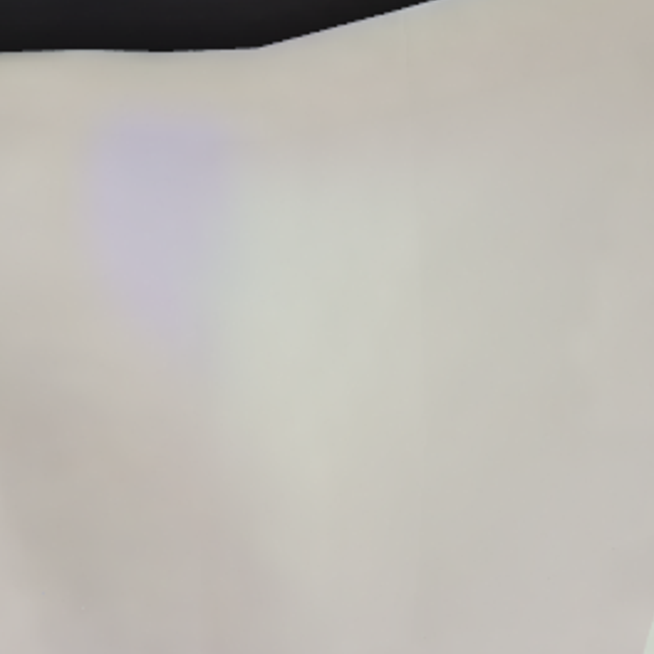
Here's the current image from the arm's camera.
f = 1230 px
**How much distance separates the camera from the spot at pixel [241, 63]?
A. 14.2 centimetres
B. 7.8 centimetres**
B

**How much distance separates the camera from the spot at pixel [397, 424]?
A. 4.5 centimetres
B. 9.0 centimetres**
B

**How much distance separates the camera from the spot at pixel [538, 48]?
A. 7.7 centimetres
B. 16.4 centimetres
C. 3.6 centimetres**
A

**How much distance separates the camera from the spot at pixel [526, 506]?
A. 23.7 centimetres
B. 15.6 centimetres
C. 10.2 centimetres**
C

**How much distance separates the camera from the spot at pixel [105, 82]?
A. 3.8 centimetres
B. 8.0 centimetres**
B

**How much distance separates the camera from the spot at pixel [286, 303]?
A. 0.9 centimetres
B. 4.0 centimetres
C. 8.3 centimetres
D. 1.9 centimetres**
C

